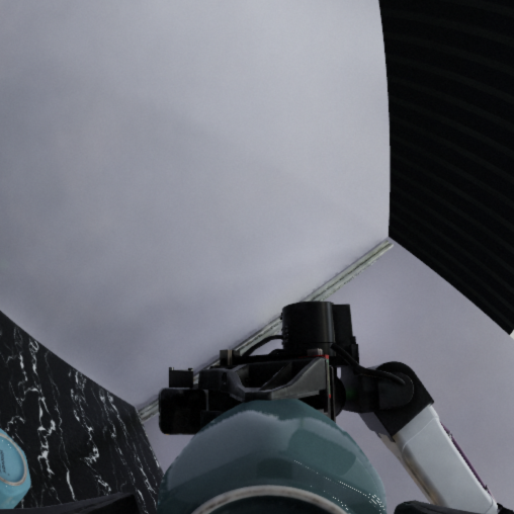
The spot at pixel (337, 309): nearer than 20 cm to the end effector's fingertips? True or false? False.
